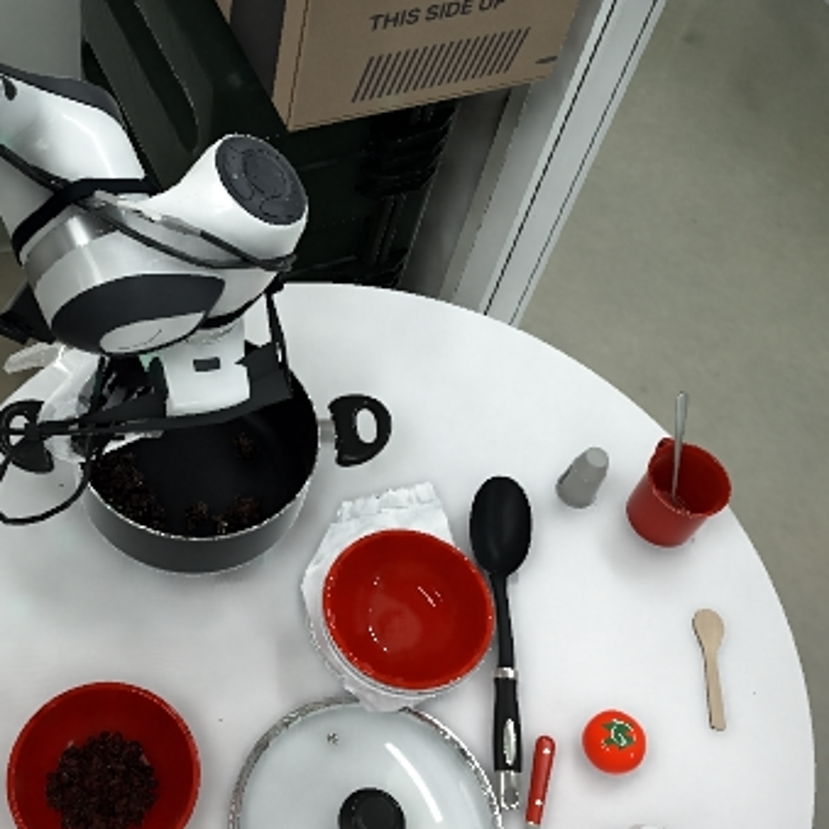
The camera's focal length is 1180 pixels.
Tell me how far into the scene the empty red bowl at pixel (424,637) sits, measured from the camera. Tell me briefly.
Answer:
It's about 1.16 m away.
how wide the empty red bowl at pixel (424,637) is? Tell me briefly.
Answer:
0.16 m, roughly.
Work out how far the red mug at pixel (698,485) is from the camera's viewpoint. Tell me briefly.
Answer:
That's 1.27 m.
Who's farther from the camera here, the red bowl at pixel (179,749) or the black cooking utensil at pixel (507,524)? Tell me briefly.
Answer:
The farther one is the black cooking utensil.
